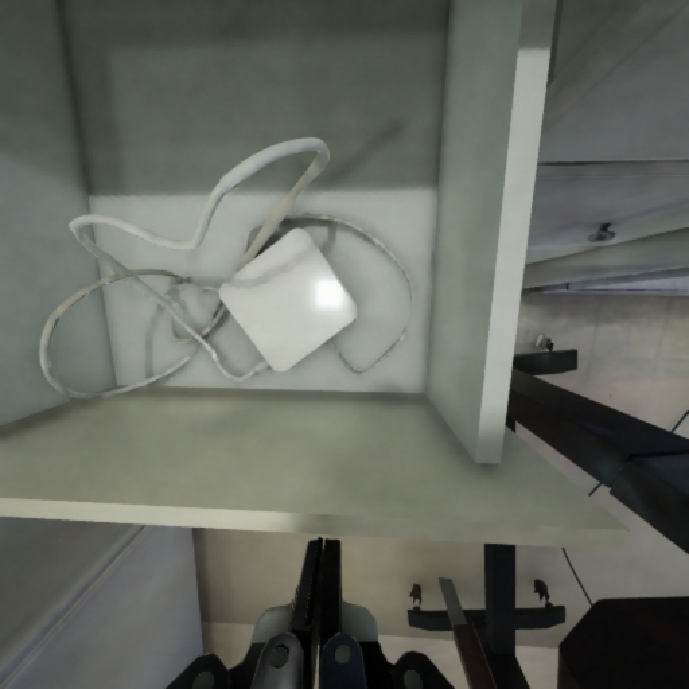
1. What's the camera's distance to the spot at (681,232), in cm? Format: JSON
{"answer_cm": 38.5}
2. Is the distance from the camera to the white power adapter at (285,319) smaller than the distance from the camera to the spot at (289,404)? Format: JSON
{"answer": true}
3. Tell me the distance from the camera to the spot at (401,617). In cm, please. Format: JSON
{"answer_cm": 116.7}
